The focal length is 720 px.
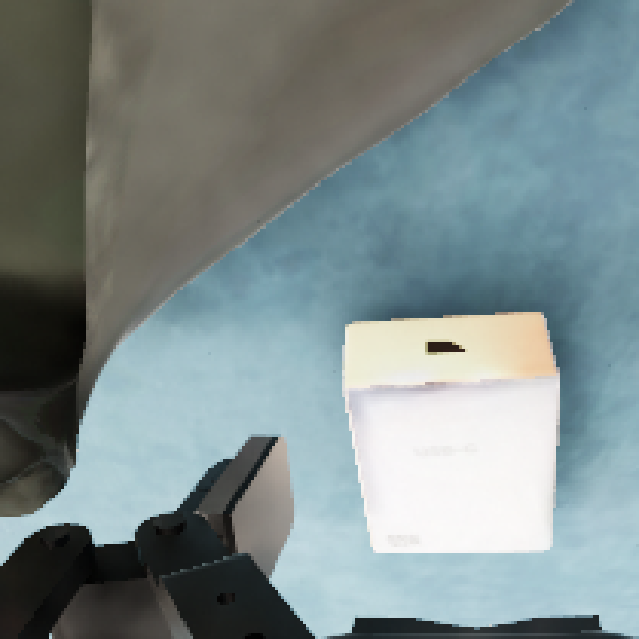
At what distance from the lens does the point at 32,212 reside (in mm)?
178

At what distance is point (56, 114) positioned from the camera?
0.528 feet

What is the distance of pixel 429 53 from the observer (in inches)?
4.61

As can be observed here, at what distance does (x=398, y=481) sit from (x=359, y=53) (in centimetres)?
11.5

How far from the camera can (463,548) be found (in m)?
0.209

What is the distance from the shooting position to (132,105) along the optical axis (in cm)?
14.0

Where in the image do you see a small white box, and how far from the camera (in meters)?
(414, 426), 0.177 meters

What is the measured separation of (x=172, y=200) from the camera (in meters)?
0.150

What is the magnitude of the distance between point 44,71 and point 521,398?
0.138 metres

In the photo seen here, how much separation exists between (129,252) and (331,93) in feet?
0.183

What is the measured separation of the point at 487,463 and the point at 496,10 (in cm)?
11.7

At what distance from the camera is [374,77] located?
0.406ft

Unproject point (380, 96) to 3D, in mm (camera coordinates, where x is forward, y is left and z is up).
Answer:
(124, -10, 40)

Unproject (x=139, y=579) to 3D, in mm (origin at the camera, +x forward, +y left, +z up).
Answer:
(103, 29, -39)

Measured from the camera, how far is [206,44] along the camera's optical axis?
5.29 inches
